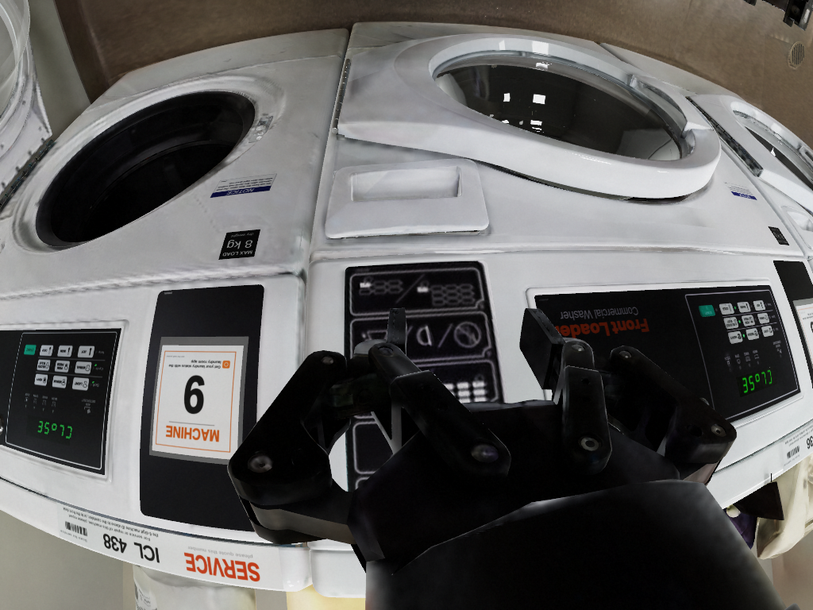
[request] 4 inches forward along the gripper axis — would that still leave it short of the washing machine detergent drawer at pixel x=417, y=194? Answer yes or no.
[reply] yes
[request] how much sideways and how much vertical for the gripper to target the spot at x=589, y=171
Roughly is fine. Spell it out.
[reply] six inches to the right; three inches up
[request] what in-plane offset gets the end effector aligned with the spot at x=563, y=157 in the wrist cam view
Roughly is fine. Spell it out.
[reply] five inches to the right; three inches up
